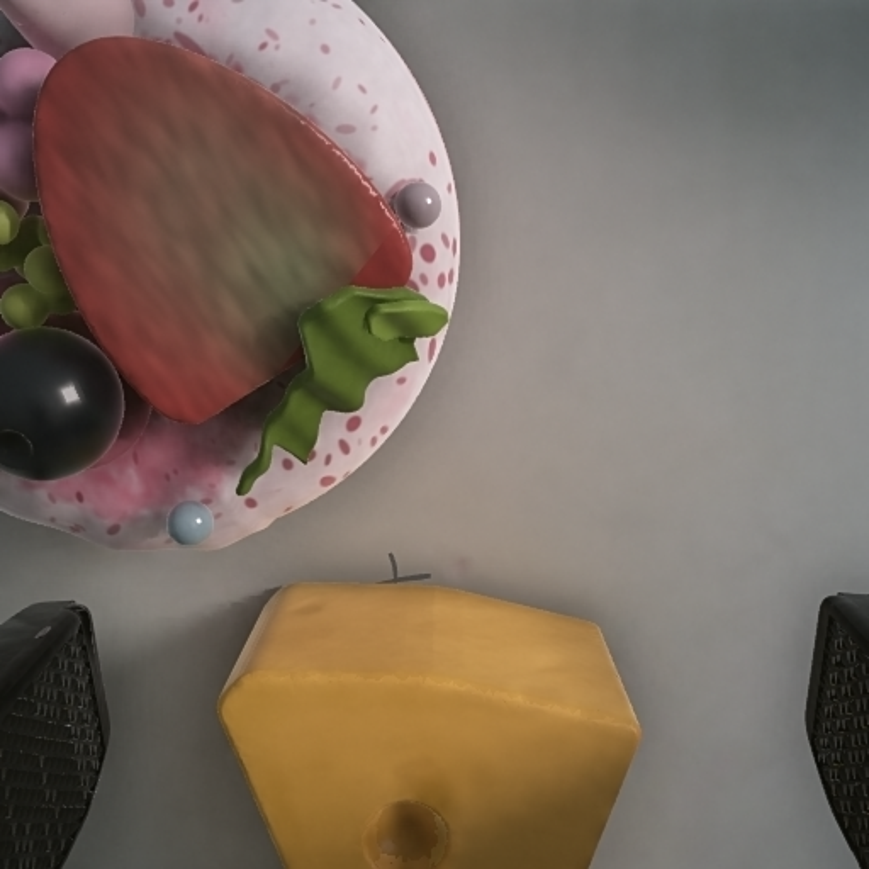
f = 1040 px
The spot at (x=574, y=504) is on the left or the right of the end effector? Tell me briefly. It's right for the spot at (x=574, y=504).
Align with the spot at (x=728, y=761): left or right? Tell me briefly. For the spot at (x=728, y=761), it's right.
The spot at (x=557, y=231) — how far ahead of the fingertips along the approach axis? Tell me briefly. 1.3 inches.
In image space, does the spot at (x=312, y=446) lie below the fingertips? No.
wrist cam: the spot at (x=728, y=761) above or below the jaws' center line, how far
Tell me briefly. Target offset 1.1 inches down.
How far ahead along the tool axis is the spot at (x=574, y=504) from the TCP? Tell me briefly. Roughly 0.9 inches ahead of the tips.
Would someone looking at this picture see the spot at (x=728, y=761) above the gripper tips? No.
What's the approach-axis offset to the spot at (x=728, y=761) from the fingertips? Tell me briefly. 0.6 inches in the pointing direction.
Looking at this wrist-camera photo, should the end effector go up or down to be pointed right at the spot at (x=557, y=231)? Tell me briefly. Direction: up.
